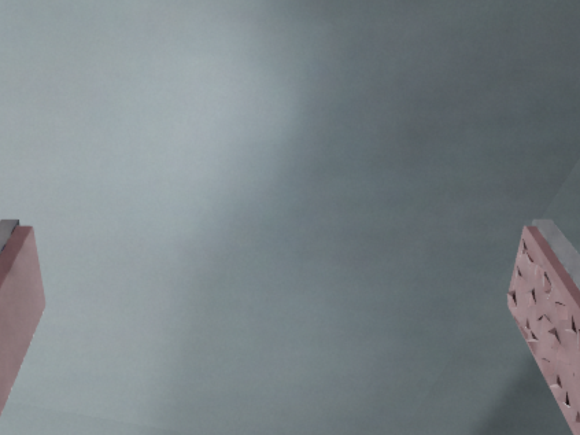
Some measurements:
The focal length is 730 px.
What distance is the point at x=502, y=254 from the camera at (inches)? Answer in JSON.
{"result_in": 44.6}
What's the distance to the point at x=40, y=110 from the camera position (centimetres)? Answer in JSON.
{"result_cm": 97.4}
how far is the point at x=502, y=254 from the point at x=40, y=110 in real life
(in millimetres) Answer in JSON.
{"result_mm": 707}
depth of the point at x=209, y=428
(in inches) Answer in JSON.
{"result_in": 57.1}
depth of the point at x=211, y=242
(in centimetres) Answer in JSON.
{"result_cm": 112.6}
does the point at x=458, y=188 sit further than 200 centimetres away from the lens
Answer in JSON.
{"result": false}
